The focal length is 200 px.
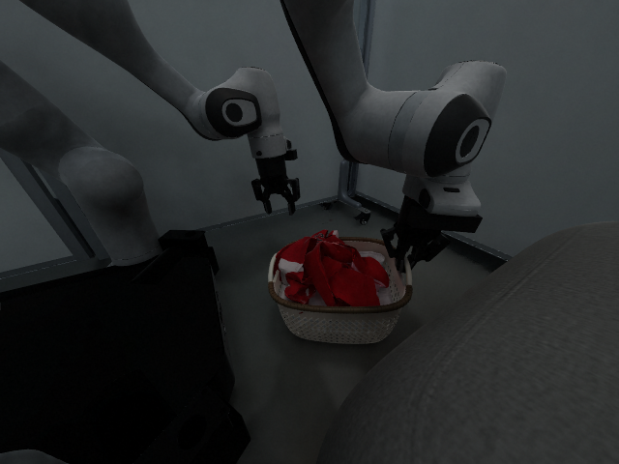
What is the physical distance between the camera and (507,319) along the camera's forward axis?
0.497ft

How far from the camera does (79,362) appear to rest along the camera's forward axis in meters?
0.309

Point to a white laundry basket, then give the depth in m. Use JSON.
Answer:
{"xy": [348, 319], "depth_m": 0.386}

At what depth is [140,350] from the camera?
32.5 cm

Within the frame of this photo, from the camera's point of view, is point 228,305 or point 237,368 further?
point 228,305

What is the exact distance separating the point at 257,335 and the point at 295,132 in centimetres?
69.8

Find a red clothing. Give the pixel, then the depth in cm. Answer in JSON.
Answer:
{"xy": [338, 279], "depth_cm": 41.3}

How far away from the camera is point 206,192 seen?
71.2cm

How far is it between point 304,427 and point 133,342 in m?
0.317

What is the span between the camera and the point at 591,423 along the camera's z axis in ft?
0.299

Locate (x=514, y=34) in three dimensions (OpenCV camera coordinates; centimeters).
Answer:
(49.3, -47.7, 49.3)

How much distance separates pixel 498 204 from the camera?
0.606 meters

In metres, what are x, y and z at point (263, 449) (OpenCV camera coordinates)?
(-0.072, 0.344, 0.323)

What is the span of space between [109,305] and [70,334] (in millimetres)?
62

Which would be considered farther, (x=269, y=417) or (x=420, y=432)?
(x=269, y=417)

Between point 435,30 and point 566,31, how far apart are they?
313mm

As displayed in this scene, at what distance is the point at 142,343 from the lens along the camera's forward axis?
13.18 inches

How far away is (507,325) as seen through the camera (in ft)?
0.480

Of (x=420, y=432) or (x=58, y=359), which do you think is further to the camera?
(x=58, y=359)
